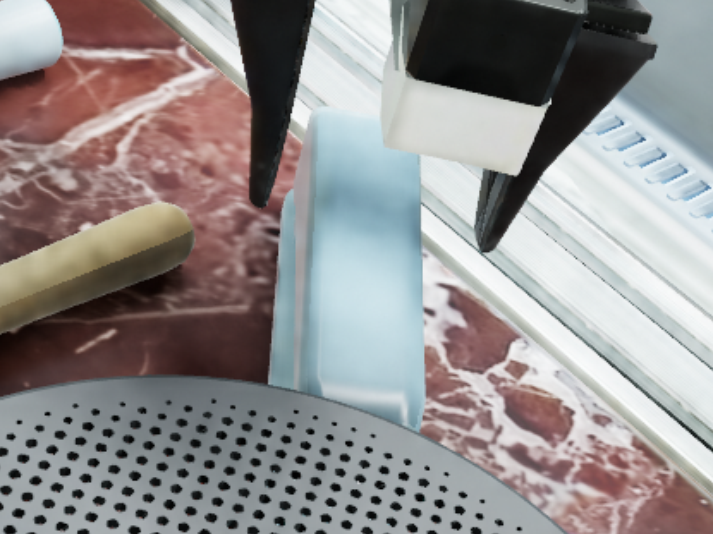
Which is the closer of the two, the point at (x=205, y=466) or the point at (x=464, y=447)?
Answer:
point at (x=205, y=466)
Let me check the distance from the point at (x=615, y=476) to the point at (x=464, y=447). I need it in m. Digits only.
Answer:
0.046
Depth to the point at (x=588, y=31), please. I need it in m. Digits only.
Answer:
0.371
